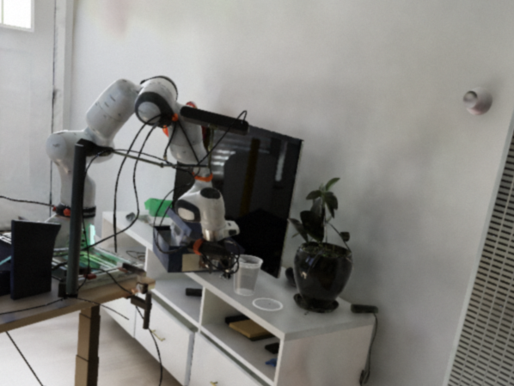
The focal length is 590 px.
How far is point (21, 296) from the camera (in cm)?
172.5
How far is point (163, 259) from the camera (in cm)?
250.2
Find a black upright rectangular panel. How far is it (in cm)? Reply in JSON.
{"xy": [24, 234], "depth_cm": 167.1}
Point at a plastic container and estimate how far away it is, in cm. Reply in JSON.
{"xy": [241, 277], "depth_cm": 230.4}
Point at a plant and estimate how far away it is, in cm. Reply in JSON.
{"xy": [325, 260], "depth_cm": 219.1}
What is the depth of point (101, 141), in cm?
195.9
